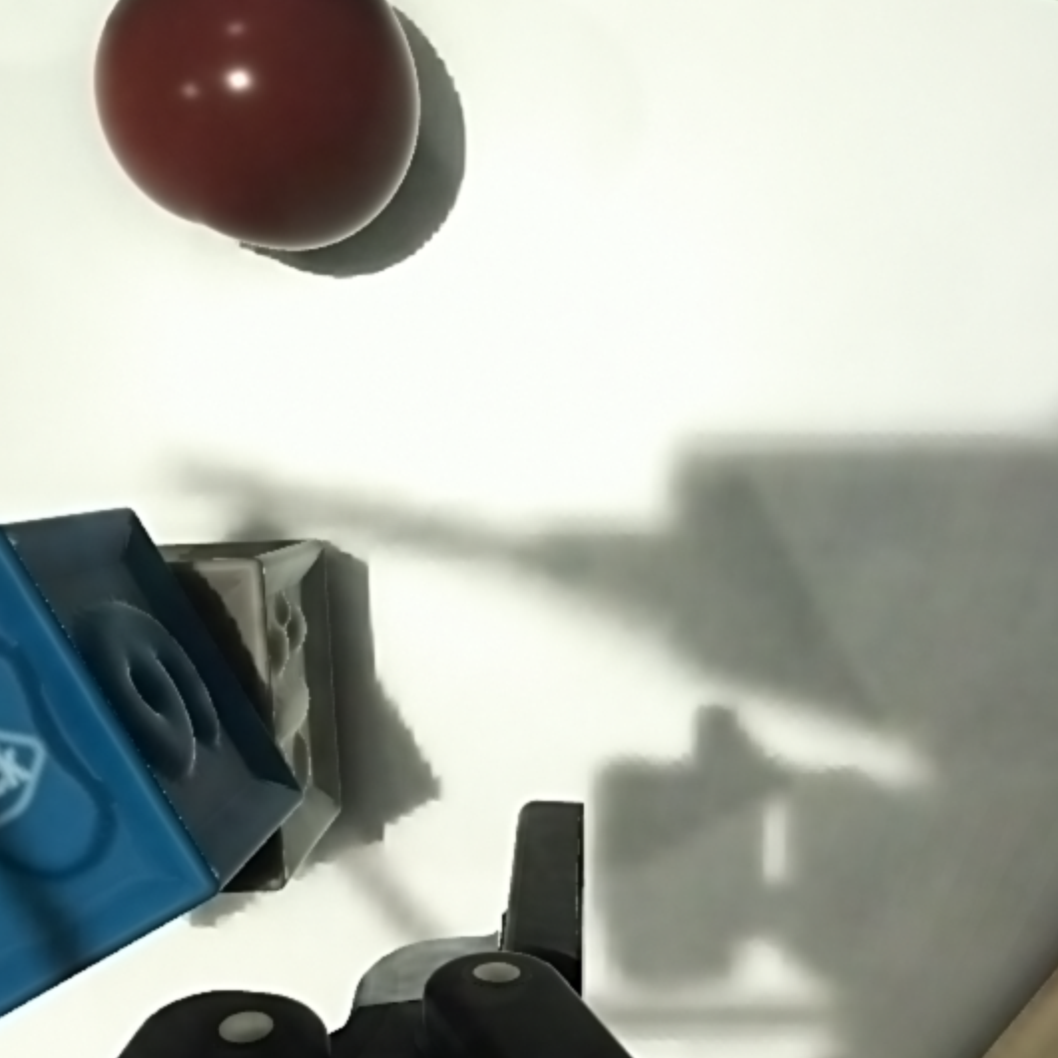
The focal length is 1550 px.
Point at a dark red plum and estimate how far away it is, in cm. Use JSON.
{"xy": [242, 136], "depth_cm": 23.4}
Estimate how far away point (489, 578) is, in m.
0.297
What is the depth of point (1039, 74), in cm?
28.1
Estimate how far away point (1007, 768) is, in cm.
30.1
